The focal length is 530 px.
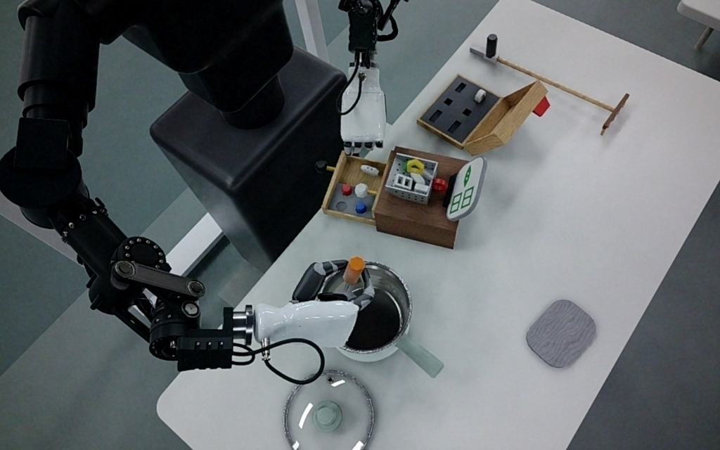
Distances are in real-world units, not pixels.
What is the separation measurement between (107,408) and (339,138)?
123.2cm

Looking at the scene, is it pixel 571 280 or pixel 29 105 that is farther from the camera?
pixel 571 280

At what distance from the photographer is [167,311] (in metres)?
0.641

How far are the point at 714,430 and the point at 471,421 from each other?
1173 millimetres

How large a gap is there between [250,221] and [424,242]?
445 mm

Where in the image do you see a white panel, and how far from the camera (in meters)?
(475,176), 0.906 meters

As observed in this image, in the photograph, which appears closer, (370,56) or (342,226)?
(370,56)

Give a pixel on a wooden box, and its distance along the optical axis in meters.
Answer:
(476, 124), 1.112 meters

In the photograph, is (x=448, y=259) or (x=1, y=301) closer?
(x=448, y=259)

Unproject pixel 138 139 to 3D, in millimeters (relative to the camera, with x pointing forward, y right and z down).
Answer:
(2263, -938, -362)

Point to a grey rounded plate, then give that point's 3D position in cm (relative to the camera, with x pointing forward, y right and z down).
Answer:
(565, 332), at (92.5, 35.6, 18.7)

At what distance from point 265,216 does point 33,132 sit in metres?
0.674

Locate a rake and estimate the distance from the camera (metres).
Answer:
(492, 53), 1.173 metres

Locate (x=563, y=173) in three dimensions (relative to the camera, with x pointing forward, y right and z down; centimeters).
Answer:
(106.5, 40.6, -10.3)

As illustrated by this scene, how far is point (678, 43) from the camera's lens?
222.5 cm

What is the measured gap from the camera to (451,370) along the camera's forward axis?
0.922 meters

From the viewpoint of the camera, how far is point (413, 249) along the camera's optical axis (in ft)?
3.360

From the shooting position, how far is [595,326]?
925 millimetres

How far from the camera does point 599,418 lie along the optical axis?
1.646m

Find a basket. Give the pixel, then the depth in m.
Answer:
(429, 171), 0.984 m

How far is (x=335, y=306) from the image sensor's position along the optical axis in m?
0.687

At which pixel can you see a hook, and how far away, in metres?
(358, 262), 0.725 metres

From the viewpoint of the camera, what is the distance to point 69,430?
1.772 meters
